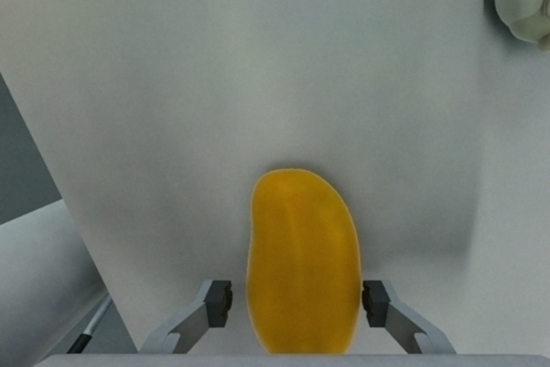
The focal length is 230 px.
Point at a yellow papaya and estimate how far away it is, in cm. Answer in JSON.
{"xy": [299, 274], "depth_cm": 10.4}
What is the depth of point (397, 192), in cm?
13.5
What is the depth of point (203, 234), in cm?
14.4
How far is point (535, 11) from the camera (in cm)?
8.4
